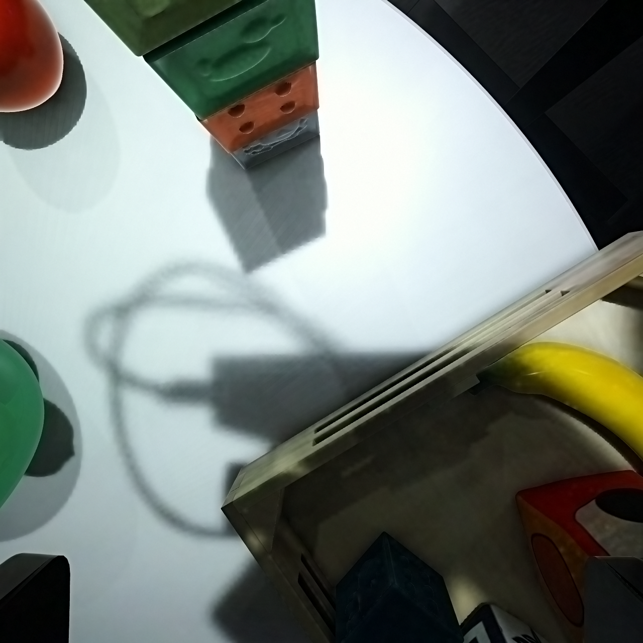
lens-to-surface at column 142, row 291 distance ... 11.5in
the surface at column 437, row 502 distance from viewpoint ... 11.5in
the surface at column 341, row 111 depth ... 10.8in
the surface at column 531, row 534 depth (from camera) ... 10.8in
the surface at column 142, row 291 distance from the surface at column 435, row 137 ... 8.6in
